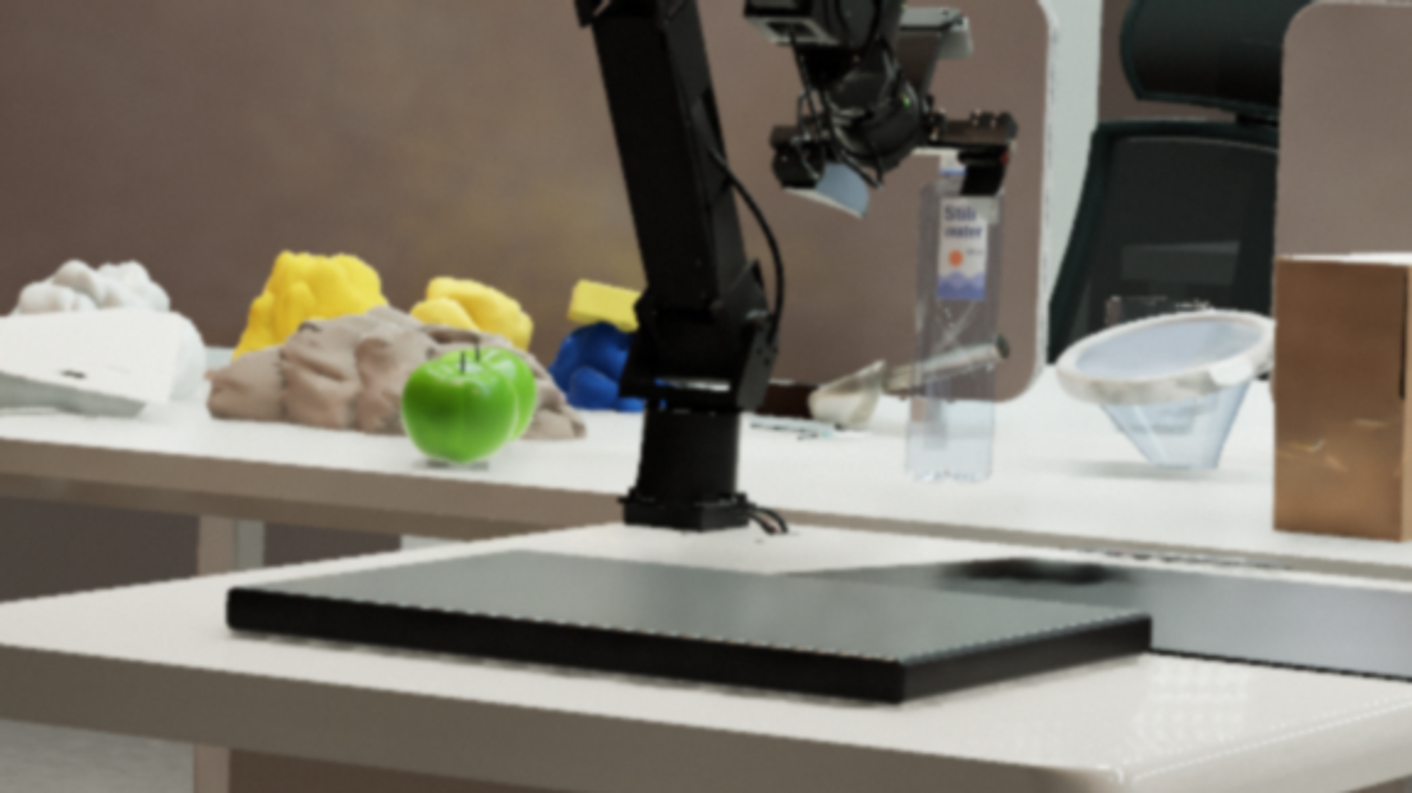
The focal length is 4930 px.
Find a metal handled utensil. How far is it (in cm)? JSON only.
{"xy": [848, 408], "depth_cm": 378.7}
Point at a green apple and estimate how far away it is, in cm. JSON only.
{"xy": [460, 413], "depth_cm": 334.6}
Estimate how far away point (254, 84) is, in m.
4.180
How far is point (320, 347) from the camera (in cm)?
367.0
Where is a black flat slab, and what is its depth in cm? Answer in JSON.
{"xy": [421, 600], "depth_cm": 238.0}
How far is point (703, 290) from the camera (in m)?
2.983
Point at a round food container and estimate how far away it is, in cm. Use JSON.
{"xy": [1133, 374], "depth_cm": 349.2}
